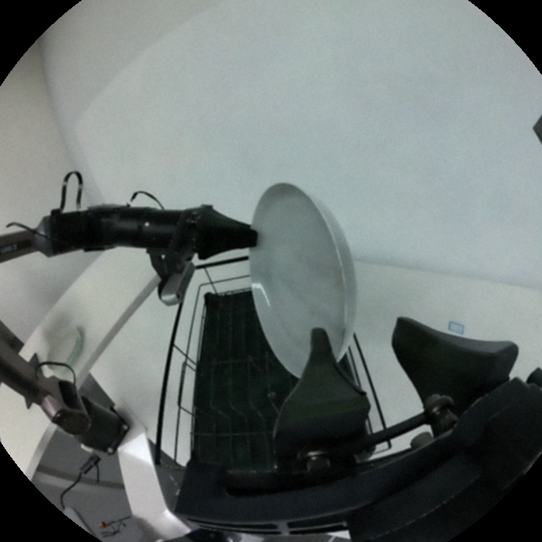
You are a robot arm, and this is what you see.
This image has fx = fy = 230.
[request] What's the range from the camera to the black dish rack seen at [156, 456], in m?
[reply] Roughly 0.200 m.
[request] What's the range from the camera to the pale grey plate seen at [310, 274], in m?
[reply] Roughly 0.192 m.
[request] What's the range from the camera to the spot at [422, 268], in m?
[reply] Roughly 0.491 m.
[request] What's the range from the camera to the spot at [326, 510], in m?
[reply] Roughly 0.025 m.
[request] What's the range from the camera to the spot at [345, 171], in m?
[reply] Roughly 0.427 m.
